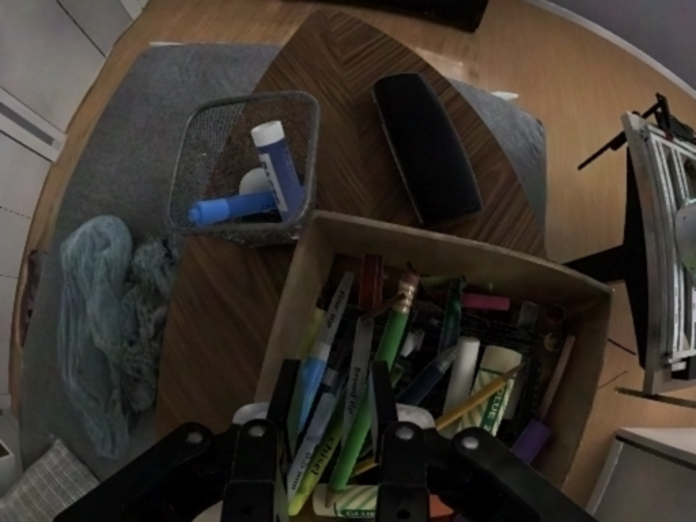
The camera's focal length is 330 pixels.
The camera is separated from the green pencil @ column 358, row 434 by nineteen centimetres.
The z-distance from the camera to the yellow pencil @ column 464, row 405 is eighteen centimetres.
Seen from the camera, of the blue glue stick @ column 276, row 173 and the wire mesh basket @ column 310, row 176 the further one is the blue glue stick.
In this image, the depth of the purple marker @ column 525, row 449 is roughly seventeen centimetres.
